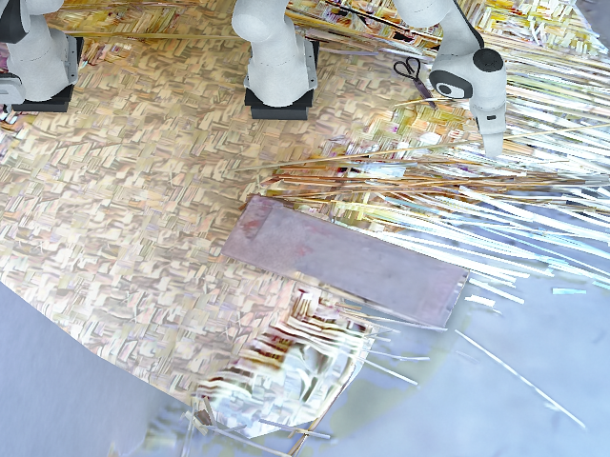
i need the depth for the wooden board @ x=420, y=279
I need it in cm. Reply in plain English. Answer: The camera is 387 cm from the wooden board @ x=420, y=279.
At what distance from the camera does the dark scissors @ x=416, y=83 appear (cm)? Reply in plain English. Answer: I'd estimate 423 cm.
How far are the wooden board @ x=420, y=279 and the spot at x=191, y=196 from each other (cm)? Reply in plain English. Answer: Best guess: 62 cm.
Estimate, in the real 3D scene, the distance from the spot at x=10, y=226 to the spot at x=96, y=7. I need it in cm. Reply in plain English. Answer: Estimated: 71 cm.
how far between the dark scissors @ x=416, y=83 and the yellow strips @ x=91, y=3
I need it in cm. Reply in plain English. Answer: Close to 92 cm.
